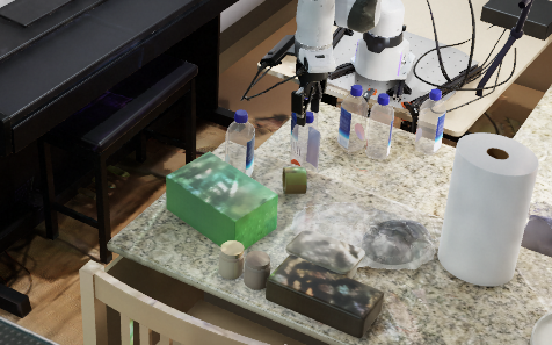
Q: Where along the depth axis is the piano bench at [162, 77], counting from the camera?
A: It's about 12.5 feet away.
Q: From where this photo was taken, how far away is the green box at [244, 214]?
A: The depth is 7.3 feet.
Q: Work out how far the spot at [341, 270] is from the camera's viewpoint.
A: That's 7.1 feet.
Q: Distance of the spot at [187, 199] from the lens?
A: I'd say 7.6 feet.
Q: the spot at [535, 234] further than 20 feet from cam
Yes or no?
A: no
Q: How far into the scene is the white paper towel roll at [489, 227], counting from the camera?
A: About 7.0 feet from the camera.
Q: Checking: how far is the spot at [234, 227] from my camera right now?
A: Its depth is about 7.3 feet.
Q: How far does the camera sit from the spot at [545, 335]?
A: It's roughly 6.9 feet from the lens.
